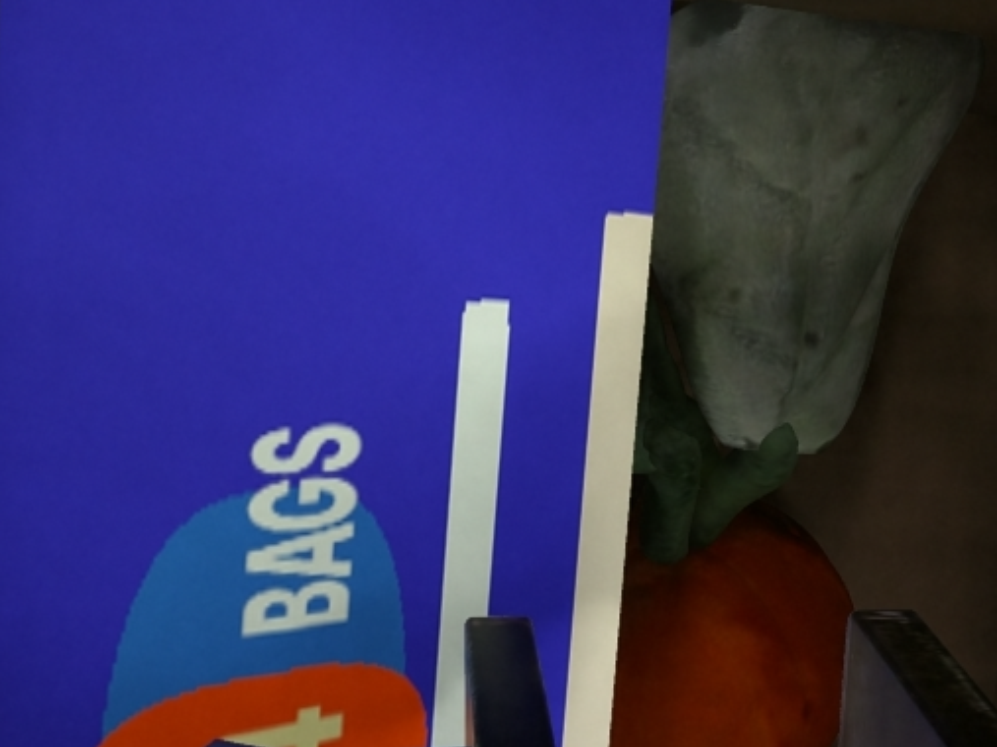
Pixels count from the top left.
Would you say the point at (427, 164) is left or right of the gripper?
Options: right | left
left
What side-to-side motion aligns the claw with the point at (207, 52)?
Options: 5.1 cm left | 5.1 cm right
5.1 cm left
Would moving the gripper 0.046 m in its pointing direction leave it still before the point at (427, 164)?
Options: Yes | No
No
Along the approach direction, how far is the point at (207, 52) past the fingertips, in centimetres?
0.5 cm
